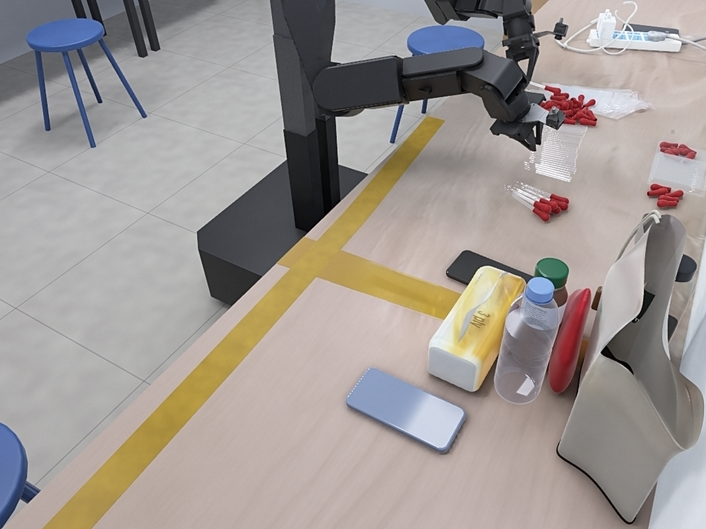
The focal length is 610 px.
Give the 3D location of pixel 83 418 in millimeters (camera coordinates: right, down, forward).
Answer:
(-758, 434, 1720)

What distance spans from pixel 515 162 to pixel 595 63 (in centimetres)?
56.5

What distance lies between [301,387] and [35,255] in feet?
5.833

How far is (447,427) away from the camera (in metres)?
0.802

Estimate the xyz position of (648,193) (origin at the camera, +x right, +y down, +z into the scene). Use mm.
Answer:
(580, -139, 1178)

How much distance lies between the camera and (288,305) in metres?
0.990

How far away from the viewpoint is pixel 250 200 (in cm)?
204.2

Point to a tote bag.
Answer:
(609, 424)

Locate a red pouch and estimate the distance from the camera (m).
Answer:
(567,352), 0.771 m

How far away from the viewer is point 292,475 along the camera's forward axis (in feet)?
2.525

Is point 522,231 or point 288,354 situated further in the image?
point 522,231

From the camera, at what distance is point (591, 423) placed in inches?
27.58

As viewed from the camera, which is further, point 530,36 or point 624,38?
point 624,38

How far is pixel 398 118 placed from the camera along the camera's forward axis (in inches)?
105.54

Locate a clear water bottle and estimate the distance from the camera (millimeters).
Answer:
(530, 332), 733 millimeters

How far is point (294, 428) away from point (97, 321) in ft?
4.585

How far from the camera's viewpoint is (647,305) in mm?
814

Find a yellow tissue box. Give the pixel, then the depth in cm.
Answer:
(472,325), 85.0 cm

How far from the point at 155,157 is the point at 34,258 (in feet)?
2.373

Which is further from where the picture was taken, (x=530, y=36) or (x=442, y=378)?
(x=530, y=36)

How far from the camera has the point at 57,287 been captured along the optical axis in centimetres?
212.2
